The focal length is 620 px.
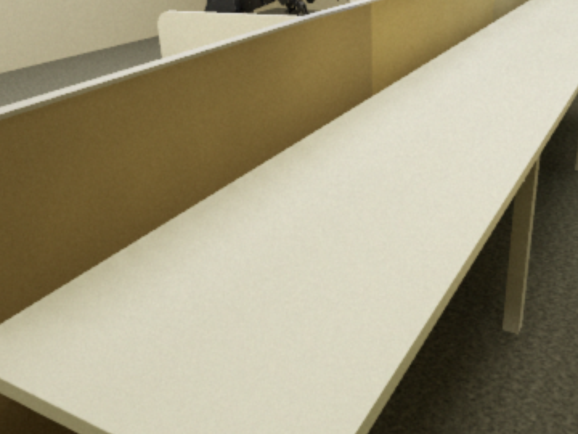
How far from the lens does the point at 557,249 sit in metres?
2.35

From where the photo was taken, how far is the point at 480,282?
2199mm

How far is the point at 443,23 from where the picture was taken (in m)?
2.34

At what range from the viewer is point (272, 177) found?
128.9 cm

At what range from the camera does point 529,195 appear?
1.72 meters

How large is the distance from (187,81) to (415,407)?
107.7 centimetres

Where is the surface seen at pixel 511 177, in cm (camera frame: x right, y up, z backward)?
(45.1, 7.8, -122.1)

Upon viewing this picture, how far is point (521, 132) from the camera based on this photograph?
1.45 m

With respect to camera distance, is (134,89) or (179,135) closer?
(134,89)

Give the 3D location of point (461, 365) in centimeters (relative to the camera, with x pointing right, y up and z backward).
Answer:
(50.9, -43.7, -183.1)

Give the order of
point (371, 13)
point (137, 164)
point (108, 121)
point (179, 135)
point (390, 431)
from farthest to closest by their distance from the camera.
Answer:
point (371, 13) → point (390, 431) → point (179, 135) → point (137, 164) → point (108, 121)

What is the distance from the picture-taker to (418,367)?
1.84 m

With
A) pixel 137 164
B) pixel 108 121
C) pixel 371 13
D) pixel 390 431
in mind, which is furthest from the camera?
pixel 371 13

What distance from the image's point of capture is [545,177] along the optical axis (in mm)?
2946

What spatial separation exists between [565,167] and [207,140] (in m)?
2.36

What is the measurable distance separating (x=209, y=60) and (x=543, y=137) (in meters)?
0.79

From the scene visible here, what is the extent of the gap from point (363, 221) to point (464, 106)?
72.0 centimetres

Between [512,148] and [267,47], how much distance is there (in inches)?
23.74

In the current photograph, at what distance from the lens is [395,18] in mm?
1942

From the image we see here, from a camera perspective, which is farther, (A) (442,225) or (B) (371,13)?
(B) (371,13)

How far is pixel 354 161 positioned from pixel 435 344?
83.5 cm

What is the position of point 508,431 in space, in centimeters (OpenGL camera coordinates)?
(56.4, -55.0, -160.5)

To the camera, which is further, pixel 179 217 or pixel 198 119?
pixel 198 119
